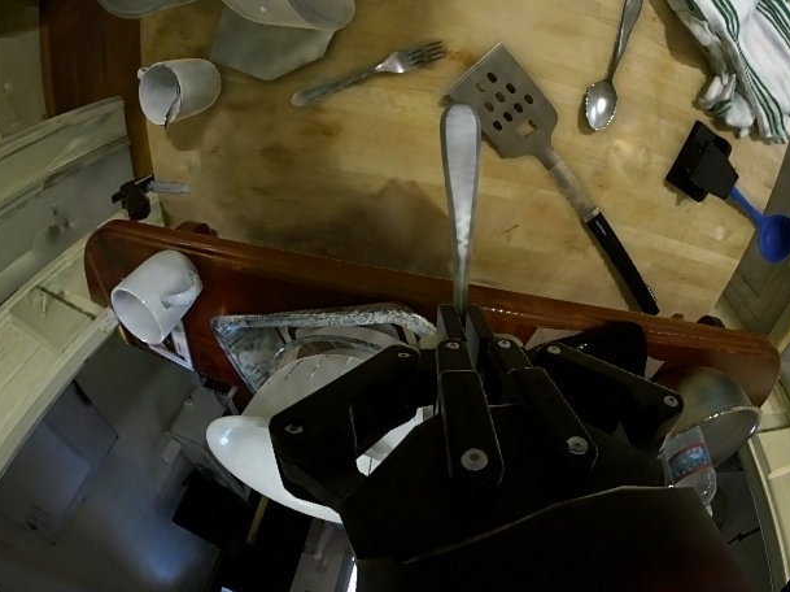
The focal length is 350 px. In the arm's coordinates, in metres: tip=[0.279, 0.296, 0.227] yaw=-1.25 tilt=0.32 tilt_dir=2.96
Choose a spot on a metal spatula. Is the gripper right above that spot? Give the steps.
Metal spatula: at (544, 131)
Spot straight below the gripper: (458, 151)
Offset right in the image: about 0.105 m
Offset up in the image: about 0.039 m
Image right, in the arm's axes = (cos(yaw), sin(yaw)) = (cos(-1.25), sin(-1.25)) = (0.315, -0.949)
Image up, in the arm's axes = (-sin(yaw), cos(yaw)) = (0.949, 0.315)
Move = offset right * image right + offset up * image up = 0.105 * (0.315, -0.949) + 0.039 * (0.949, 0.315) = (0.070, -0.087) m
New position = tip + move = (0.279, 0.296) + (0.070, -0.087) = (0.349, 0.209) m
Length of the move = sqrt(0.070^2 + (-0.087)^2) = 0.112 m
Lined up (within 0.02 m)? 0.112 >= 0.02, so no
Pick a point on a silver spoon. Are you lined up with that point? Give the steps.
Silver spoon: at (596, 103)
Spot straight below the gripper: (458, 151)
Offset right in the image: about 0.167 m
Offset up in the image: about 0.088 m
Image right, in the arm's axes = (cos(yaw), sin(yaw)) = (cos(-1.25), sin(-1.25)) = (0.315, -0.949)
Image up, in the arm's axes = (-sin(yaw), cos(yaw)) = (0.949, 0.315)
Move = offset right * image right + offset up * image up = 0.167 * (0.315, -0.949) + 0.088 * (0.949, 0.315) = (0.136, -0.131) m
New position = tip + move = (0.279, 0.296) + (0.136, -0.131) = (0.415, 0.165) m
Length of the move = sqrt(0.136^2 + (-0.131)^2) = 0.189 m
Lined up (within 0.02 m)? 0.189 >= 0.02, so no
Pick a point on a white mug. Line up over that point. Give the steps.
White mug: at (148, 313)
Spot straight below the gripper: (458, 151)
Offset right in the image: about -0.356 m
Offset up in the image: about -0.147 m
Image right, in the arm's axes = (cos(yaw), sin(yaw)) = (cos(-1.25), sin(-1.25)) = (0.315, -0.949)
Image up, in the arm's axes = (-sin(yaw), cos(yaw)) = (0.949, 0.315)
Move = offset right * image right + offset up * image up = -0.356 * (0.315, -0.949) + (-0.147) * (0.949, 0.315) = (-0.252, 0.292) m
New position = tip + move = (0.279, 0.296) + (-0.252, 0.292) = (0.027, 0.588) m
Length of the move = sqrt((-0.252)^2 + 0.292^2) = 0.386 m
Lined up already (within 0.02 m)? 0.386 >= 0.02, so no
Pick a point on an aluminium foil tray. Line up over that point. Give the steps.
Aluminium foil tray: at (251, 339)
Spot straight below the gripper: (458, 151)
Offset right in the image: about -0.225 m
Offset up in the image: about -0.189 m
Image right, in the arm's axes = (cos(yaw), sin(yaw)) = (cos(-1.25), sin(-1.25)) = (0.315, -0.949)
Image up, in the arm's axes = (-sin(yaw), cos(yaw)) = (0.949, 0.315)
Move = offset right * image right + offset up * image up = -0.225 * (0.315, -0.949) + (-0.189) * (0.949, 0.315) = (-0.250, 0.154) m
New position = tip + move = (0.279, 0.296) + (-0.250, 0.154) = (0.029, 0.450) m
Length of the move = sqrt((-0.250)^2 + 0.154^2) = 0.294 m
Lined up already (within 0.02 m)? 0.294 >= 0.02, so no
